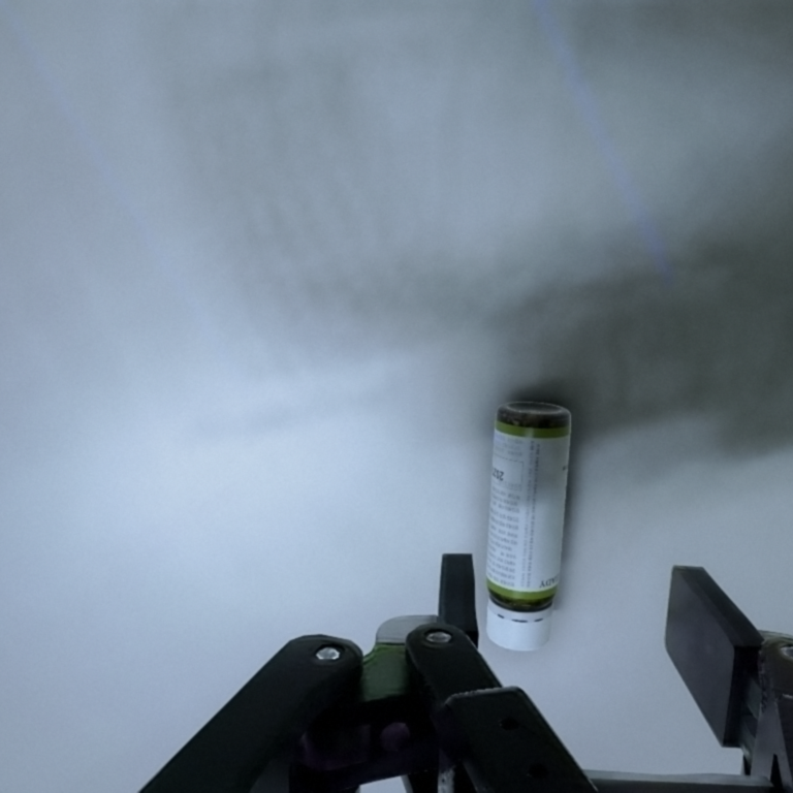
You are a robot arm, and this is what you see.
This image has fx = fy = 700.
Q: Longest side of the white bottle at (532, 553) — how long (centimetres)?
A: Approx. 7.0 cm.
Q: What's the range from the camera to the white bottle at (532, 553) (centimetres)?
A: Approx. 21.6 cm.
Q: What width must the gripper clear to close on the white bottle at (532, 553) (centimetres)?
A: Approx. 2.3 cm.
